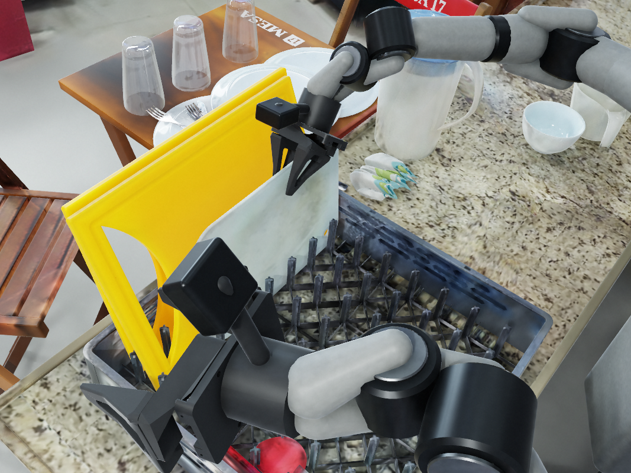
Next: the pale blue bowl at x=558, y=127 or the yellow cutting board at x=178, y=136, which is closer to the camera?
yellow cutting board
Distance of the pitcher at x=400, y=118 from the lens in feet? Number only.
4.2
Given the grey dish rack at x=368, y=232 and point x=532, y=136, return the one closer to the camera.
grey dish rack at x=368, y=232
